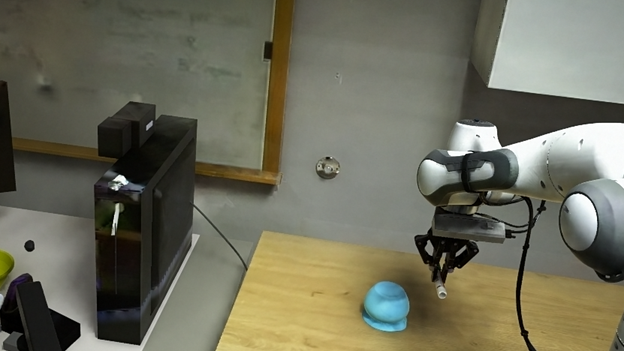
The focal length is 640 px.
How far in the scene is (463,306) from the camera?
1.514m

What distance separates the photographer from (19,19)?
189.7cm

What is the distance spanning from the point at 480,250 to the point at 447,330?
723 mm

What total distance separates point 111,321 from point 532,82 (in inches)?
45.51

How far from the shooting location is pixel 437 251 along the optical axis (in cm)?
131.0

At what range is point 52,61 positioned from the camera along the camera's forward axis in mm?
1942

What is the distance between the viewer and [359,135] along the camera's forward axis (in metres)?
1.968

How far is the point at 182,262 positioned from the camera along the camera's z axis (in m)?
1.843

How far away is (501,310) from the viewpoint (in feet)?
4.980

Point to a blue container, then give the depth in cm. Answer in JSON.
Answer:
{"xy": [381, 304], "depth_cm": 137.6}

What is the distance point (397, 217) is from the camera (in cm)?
206.8

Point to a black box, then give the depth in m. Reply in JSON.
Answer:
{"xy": [145, 231], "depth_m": 1.412}

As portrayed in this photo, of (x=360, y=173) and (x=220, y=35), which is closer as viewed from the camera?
(x=220, y=35)

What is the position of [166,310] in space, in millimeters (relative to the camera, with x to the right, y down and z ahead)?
(-378, 349, 1640)

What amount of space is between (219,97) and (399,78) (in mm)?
548

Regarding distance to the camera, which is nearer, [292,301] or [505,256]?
[292,301]

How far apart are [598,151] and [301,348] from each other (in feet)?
2.403

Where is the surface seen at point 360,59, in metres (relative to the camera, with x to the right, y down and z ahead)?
(0.143, -0.341, 1.875)
